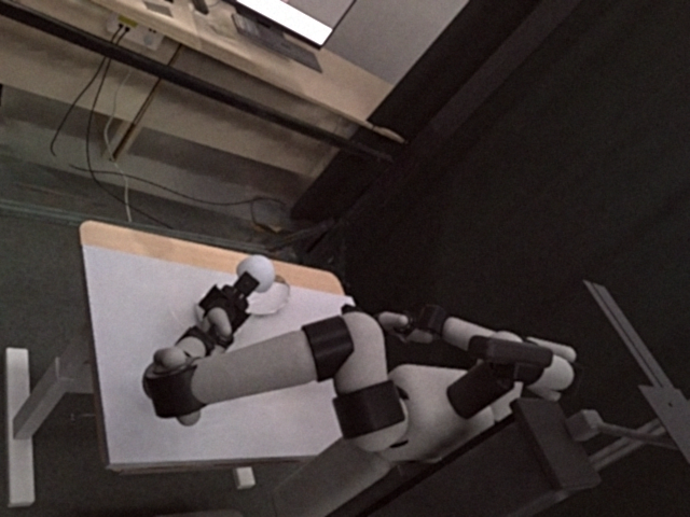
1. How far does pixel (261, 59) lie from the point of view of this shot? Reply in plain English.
In this image, the depth of pixel (261, 59) is roughly 239 cm.
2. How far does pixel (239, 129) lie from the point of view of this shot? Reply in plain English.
In this image, the depth of pixel (239, 129) is roughly 267 cm.
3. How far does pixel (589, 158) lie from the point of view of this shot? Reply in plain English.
In this image, the depth of pixel (589, 158) is roughly 222 cm.
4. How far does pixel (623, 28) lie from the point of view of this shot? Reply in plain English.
In this image, the depth of pixel (623, 28) is roughly 230 cm.
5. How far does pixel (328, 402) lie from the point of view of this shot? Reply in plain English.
In this image, the depth of pixel (328, 402) is roughly 151 cm.
